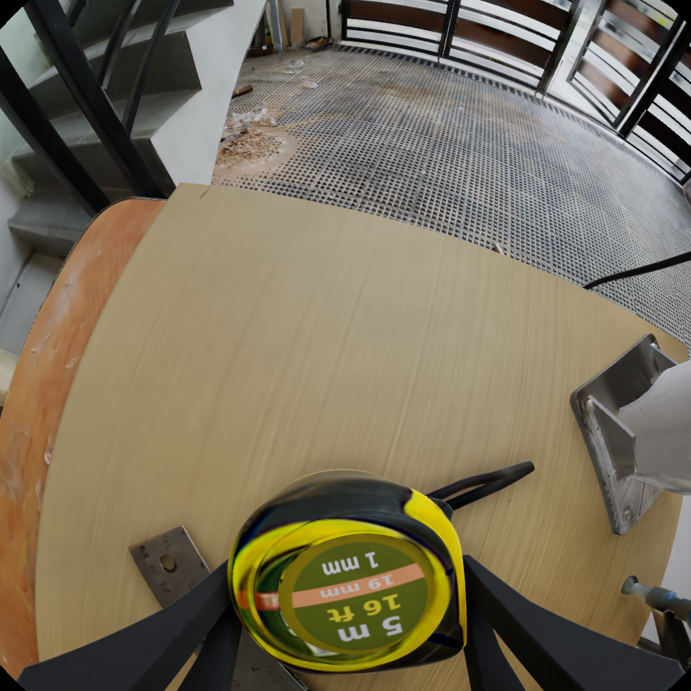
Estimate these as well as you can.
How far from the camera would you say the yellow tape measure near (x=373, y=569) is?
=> 2.6 inches
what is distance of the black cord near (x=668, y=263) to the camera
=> 5.9 inches
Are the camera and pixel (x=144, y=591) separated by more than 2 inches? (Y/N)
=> Y
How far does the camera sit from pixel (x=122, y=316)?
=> 5.9 inches
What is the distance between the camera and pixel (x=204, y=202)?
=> 6.9 inches
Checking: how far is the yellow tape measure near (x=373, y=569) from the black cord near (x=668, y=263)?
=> 10.8 inches
